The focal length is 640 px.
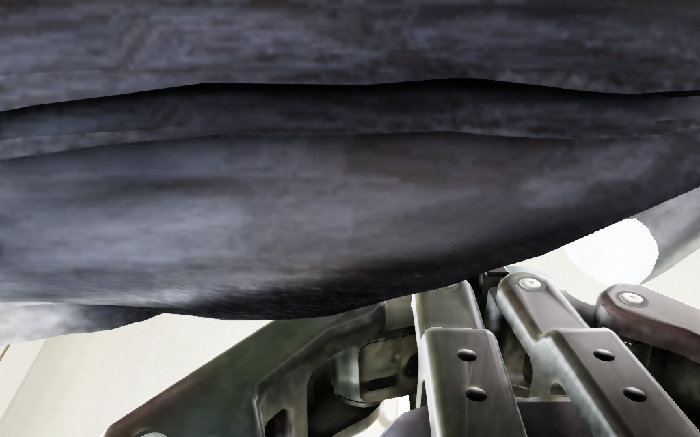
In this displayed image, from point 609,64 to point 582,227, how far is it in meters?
0.023

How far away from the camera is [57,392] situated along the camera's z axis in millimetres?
1620

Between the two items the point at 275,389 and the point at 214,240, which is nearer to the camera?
the point at 214,240

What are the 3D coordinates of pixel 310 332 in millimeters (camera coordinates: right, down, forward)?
(-7, 20, 110)

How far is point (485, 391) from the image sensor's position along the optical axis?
90 mm

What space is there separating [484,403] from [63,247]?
6.1cm

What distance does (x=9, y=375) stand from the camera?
1.499 metres

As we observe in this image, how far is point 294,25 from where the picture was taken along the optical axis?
0.121ft

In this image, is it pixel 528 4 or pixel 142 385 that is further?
pixel 142 385

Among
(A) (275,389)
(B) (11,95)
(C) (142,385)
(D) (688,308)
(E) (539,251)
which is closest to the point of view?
(B) (11,95)

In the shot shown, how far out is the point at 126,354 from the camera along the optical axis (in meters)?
1.750

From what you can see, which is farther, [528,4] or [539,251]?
[539,251]

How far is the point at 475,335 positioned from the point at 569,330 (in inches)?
0.63

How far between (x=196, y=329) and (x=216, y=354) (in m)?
0.117

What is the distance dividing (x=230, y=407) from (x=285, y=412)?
1.7 cm

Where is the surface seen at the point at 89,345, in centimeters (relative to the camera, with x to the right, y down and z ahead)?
(-70.7, 34.4, 174.1)

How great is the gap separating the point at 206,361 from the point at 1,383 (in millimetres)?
497

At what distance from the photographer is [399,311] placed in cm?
12.8

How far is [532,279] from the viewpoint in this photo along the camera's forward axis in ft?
0.420

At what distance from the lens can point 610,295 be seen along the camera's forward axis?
0.124 metres

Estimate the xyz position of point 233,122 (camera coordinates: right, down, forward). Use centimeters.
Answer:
(-0.8, -0.6, 4.2)

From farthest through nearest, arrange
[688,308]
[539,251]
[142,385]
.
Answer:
[142,385]
[688,308]
[539,251]

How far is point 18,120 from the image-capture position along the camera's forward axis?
0.125ft
